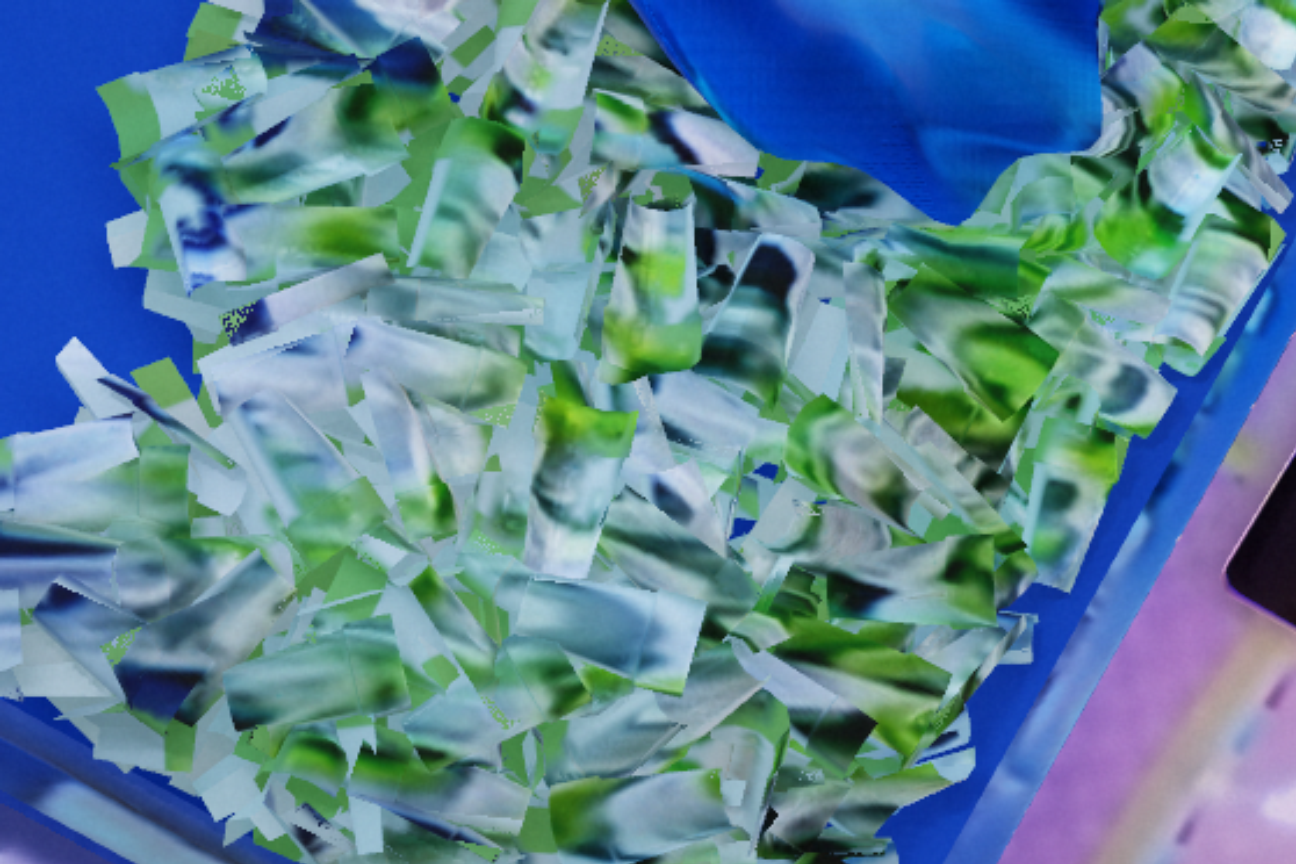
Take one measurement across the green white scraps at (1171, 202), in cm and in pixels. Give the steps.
Physical size ≈ 2.9 cm
Opposite edges: (1136, 174), (1200, 225)
Size in pixels = √((1200 - 1136)² + (225 - 174)²) = 82 px
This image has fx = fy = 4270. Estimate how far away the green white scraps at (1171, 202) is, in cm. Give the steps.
Distance from the camera = focal length · physical size / size in pixels = 4270 · 2.9 / 82 = 151.0 cm
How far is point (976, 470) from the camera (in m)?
1.491
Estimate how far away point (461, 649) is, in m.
1.385
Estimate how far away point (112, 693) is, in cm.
139.5
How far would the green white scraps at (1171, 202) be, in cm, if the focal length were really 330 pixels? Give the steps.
Distance from the camera = focal length · physical size / size in pixels = 330 · 2.9 / 82 = 11.7 cm
